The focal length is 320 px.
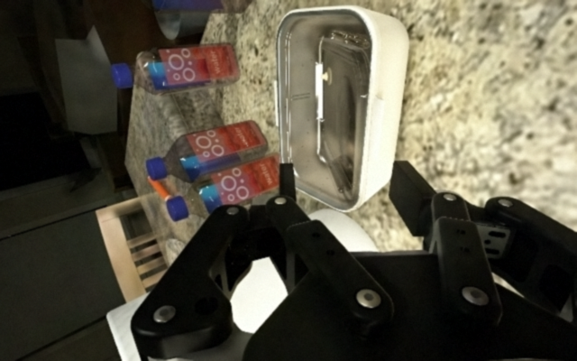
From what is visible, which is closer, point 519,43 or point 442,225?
point 442,225

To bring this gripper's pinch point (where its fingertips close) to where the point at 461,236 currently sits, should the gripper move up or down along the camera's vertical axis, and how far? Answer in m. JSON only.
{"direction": "down", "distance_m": 0.019}

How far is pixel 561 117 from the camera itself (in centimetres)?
21.4

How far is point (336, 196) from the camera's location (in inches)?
13.21

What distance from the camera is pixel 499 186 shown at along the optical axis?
0.842 feet

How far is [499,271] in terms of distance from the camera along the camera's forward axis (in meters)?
0.12

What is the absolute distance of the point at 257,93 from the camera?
482 mm

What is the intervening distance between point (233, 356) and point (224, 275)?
3.2 centimetres

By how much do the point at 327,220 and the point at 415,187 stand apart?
26.2 centimetres

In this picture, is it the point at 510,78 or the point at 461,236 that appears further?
the point at 510,78

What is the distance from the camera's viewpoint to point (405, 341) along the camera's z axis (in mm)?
73

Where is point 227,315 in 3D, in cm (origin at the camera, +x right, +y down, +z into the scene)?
(-1.5, 3.3, 7.8)

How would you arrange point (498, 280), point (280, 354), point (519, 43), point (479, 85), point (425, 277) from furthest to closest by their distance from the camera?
point (498, 280) > point (479, 85) > point (519, 43) > point (425, 277) > point (280, 354)

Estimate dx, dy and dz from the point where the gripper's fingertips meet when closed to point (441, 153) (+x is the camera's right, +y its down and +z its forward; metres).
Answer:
(0.109, -0.022, 0.113)

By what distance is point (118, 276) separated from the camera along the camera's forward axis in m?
0.85

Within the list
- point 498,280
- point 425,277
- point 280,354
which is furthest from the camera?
point 498,280

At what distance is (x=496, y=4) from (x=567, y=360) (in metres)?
0.24

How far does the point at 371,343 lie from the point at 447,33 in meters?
0.26

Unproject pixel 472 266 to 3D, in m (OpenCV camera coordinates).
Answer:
(0.049, 0.023, 0.084)

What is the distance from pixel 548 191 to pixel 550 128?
4.6 cm

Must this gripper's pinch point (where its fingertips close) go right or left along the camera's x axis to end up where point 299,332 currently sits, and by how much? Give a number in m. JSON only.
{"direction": "left", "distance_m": 0.026}

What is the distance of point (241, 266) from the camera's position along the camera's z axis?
4.91 inches

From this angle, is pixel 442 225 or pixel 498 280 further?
pixel 498 280

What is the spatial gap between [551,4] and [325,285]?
9.47 inches

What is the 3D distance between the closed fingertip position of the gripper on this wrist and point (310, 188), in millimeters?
185

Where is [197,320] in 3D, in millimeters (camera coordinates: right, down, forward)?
(-21, 33, 75)

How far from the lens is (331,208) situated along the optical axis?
42.8 cm
